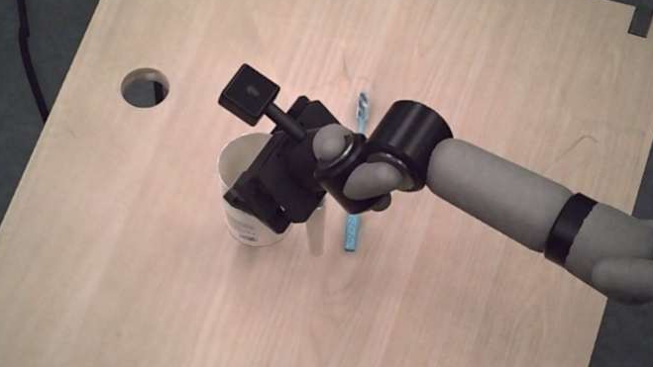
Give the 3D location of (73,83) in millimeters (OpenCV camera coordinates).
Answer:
(-261, -103, 2578)

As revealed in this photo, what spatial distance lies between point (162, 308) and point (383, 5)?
427 millimetres

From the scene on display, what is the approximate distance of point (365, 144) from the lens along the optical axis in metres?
2.15

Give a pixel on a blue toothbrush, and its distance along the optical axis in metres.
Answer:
[348, 243], 2.467 metres

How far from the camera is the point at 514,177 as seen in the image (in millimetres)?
2113

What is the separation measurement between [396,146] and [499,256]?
0.38 meters

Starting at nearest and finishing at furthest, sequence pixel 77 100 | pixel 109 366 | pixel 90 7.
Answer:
1. pixel 109 366
2. pixel 77 100
3. pixel 90 7

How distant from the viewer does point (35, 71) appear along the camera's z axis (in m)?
3.34

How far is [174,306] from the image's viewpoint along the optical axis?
2437 millimetres

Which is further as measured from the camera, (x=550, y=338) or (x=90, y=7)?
(x=90, y=7)

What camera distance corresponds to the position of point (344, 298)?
2.44 meters

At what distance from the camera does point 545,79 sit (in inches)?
101.51

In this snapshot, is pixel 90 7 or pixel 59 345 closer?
pixel 59 345

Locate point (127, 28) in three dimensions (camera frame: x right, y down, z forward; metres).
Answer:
(-0.209, -0.163, 2.615)

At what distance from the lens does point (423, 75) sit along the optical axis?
8.469ft

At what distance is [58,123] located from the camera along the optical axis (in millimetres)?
2552

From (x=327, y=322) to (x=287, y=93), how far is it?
0.27 m

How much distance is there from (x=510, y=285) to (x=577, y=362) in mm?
105
